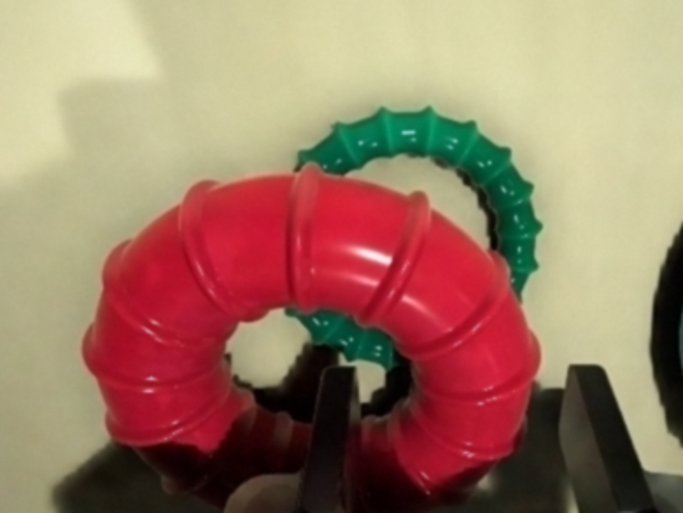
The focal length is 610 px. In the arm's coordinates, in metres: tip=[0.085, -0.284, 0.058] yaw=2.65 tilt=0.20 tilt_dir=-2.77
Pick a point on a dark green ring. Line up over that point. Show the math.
Dark green ring: pixel (468, 146)
Going straight down, the gripper lands at: (450, 358)
Error right in the picture ~ 0.003 m
Error up in the picture ~ 0.050 m
Picture right, in the arm's axes = (cos(yaw), sin(yaw)) = (cos(2.65), sin(2.65)) = (-0.882, 0.472)
Picture up, in the arm's axes = (-sin(yaw), cos(yaw)) = (-0.472, -0.882)
Move = error right * picture right + error up * picture up = 0.003 * (-0.882, 0.472) + 0.050 * (-0.472, -0.882) = (-0.026, -0.043) m
Goal = tip + move = (0.085, -0.284) + (-0.026, -0.043) = (0.059, -0.327) m
Length of the move = sqrt((-0.026)**2 + (-0.043)**2) = 0.050 m
Lined up before the move (within 0.02 m)? 0.050 >= 0.02, so no
